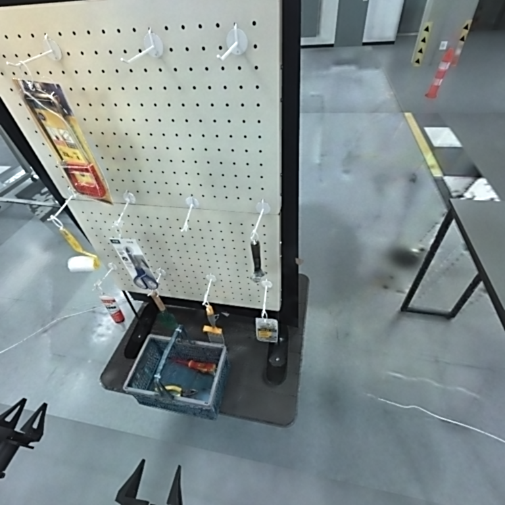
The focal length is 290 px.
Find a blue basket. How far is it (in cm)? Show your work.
Pixel: (189, 375)
Edges: (136, 358), (226, 381)
Size in the image = √((226 − 136)² + (381 − 358)²) = 93 px
True size ≈ 32.6 cm
Depth = focal length × true size / size in the image = 290 × 32.6 / 93 = 101.7 cm
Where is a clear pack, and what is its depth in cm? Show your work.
Pixel: (267, 325)
Edges: (256, 326), (277, 326)
Size in the image = 277 − 256 = 21 px
True size ≈ 6.4 cm
Depth = focal length × true size / size in the image = 290 × 6.4 / 21 = 88.4 cm
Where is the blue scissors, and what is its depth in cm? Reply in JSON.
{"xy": [135, 257], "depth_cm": 77.2}
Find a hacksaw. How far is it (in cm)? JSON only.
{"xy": [72, 166], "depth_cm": 59.6}
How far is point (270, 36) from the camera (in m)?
0.45
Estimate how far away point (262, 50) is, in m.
0.46
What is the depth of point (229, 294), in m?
0.95
